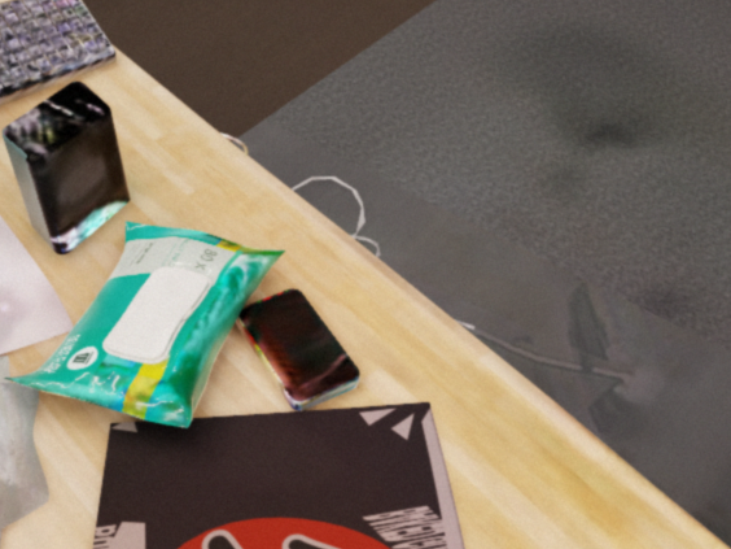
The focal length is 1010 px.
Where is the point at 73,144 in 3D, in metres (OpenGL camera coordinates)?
(-0.293, 0.130, -1.027)

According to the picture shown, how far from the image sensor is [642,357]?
7.417 feet

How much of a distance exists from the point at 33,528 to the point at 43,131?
1.289ft

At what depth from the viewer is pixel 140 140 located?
4.027ft

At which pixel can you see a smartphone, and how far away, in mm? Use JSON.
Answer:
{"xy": [292, 367], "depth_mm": 962}

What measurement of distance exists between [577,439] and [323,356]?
0.827ft

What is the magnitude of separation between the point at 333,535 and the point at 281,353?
198 millimetres

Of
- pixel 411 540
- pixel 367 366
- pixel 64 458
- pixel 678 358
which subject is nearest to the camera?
pixel 411 540

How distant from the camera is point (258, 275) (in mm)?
1021

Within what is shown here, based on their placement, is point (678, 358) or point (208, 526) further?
point (678, 358)

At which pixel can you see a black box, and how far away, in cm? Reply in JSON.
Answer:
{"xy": [90, 174], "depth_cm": 106.8}

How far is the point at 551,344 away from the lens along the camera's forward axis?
228.2 cm

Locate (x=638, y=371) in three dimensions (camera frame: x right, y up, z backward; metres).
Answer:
(0.610, -0.218, -2.231)

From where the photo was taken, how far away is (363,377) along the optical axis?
3.195ft

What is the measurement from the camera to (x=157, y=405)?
88.0 centimetres

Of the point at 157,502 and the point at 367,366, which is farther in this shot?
the point at 367,366

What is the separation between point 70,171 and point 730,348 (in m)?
1.712

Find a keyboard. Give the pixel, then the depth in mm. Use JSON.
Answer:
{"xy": [68, 42], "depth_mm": 1341}

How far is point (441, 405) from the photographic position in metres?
0.951

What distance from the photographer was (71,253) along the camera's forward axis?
1087mm
